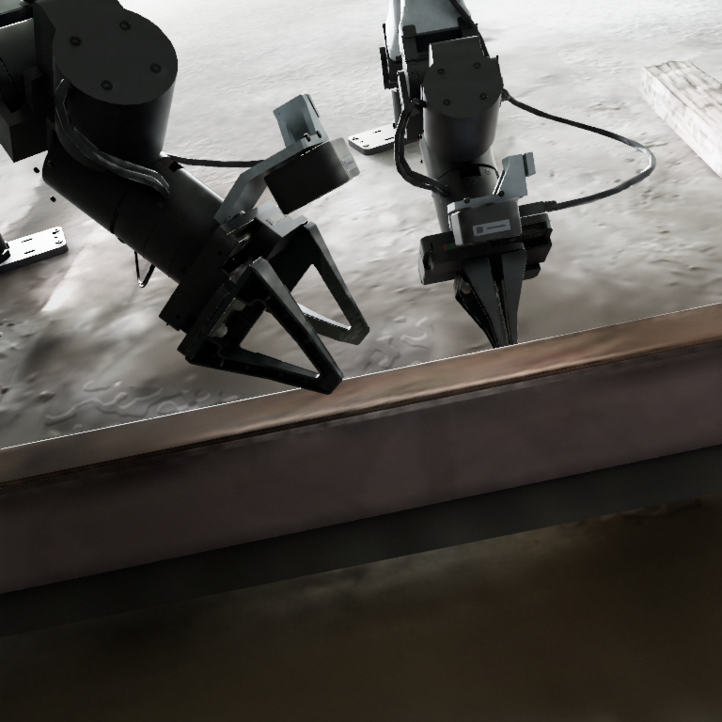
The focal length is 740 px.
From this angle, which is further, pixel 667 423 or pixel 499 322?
pixel 499 322

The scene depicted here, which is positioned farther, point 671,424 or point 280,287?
point 671,424

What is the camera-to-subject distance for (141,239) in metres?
0.42

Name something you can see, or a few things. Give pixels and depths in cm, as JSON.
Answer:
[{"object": "long reddish-brown board", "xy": [582, 400], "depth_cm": 45.7}]

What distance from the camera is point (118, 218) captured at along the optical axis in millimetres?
415

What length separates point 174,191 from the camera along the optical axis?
41.3cm

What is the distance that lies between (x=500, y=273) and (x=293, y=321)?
0.738 feet

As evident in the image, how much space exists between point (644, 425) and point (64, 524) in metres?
0.37

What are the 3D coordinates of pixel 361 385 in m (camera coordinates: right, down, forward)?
(0.000, 0.016, 0.467)

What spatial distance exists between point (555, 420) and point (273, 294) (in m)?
0.20

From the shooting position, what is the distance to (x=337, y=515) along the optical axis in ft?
1.59

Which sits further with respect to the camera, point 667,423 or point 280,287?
point 667,423

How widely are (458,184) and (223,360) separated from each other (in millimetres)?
278

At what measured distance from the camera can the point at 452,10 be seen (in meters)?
0.63

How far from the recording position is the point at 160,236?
41.3cm

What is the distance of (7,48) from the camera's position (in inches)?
16.04

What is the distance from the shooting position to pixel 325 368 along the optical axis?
0.41 meters

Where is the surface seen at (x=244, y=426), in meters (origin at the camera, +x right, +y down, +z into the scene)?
(-0.071, 0.040, 0.452)
